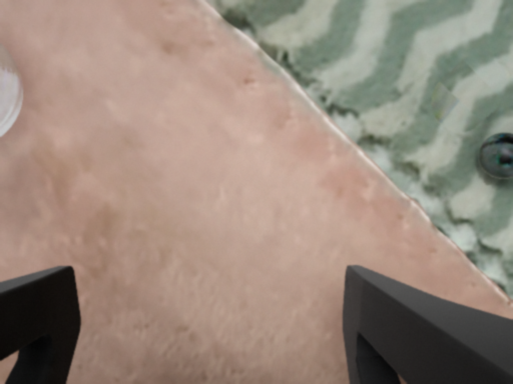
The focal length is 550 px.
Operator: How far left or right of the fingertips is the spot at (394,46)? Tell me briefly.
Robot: Probably 4.8 cm to the right.
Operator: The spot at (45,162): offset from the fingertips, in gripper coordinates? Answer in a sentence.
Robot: The gripper should go 4.5 cm to the left, 1.4 cm up and 4.0 cm forward.
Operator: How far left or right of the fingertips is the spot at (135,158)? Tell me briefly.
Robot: Probably 2.3 cm to the left.
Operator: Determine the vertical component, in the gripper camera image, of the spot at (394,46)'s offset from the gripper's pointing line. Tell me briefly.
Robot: I'd say 4.0 cm up.
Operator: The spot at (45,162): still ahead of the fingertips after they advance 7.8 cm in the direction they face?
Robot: No.
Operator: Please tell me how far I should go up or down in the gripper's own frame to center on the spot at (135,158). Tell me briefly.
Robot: Go 1.4 cm up.
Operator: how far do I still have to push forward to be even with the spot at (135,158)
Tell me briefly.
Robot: Approximately 4.4 cm.
